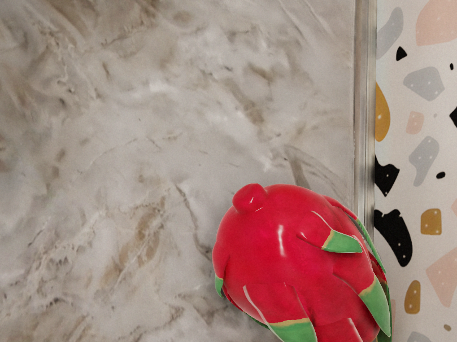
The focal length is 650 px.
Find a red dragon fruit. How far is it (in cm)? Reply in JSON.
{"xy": [303, 288], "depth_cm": 37.6}
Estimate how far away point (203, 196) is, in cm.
44.7
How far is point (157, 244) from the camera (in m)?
0.423
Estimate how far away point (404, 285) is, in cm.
52.7
